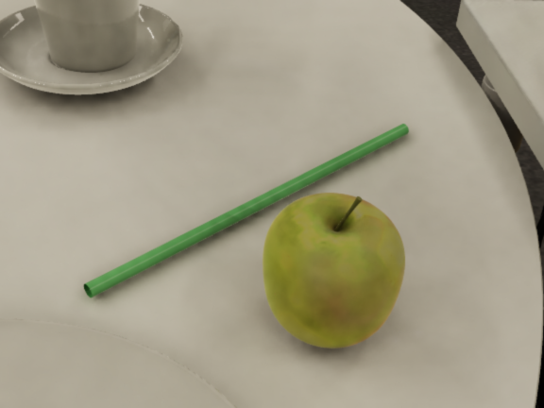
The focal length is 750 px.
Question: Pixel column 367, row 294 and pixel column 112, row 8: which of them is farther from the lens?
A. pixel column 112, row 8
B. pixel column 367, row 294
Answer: A

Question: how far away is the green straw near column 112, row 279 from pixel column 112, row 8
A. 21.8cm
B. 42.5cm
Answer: A

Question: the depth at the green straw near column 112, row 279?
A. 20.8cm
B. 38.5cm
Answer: B

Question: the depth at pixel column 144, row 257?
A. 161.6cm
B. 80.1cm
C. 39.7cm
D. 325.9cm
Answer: C

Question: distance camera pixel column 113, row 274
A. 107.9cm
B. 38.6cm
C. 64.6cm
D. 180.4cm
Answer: B

